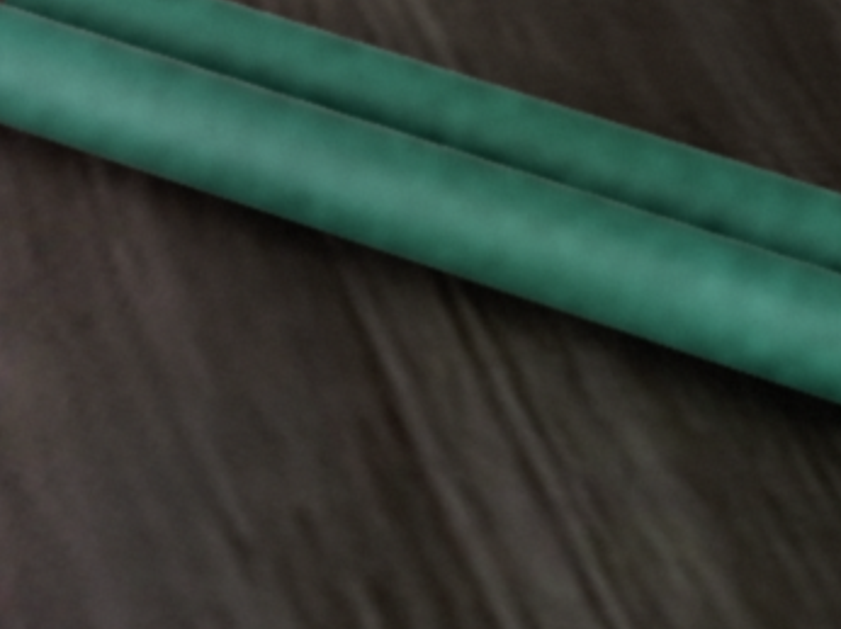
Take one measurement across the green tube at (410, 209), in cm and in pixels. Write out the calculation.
True span ~ 1.9 cm
Endpoints: (396, 254), (433, 143)
Span in pixels = sqrt((433 - 396)**2 + (254 - 143)**2) = 117 px
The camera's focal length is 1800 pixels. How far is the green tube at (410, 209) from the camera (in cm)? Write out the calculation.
Distance from the camera = focal length * true span / span in pixels = 1800 * 1.9 / 117 = 29.2 cm
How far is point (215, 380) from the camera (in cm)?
28.1
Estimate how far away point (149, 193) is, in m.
0.319
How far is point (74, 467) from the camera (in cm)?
26.4
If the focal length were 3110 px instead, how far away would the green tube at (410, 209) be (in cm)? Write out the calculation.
Distance from the camera = focal length * true span / span in pixels = 3110 * 1.9 / 117 = 50.5 cm
